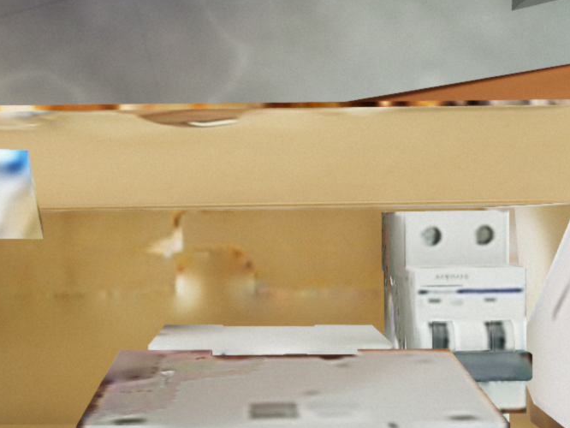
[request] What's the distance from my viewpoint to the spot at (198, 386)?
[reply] 19.1 centimetres
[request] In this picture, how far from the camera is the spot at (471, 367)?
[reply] 27.5 centimetres
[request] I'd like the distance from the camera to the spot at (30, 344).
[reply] 34.9 centimetres
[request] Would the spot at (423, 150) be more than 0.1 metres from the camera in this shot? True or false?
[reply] true
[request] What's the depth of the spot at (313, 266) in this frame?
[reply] 35.4 centimetres
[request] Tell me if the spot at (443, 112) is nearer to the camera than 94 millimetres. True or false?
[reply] false
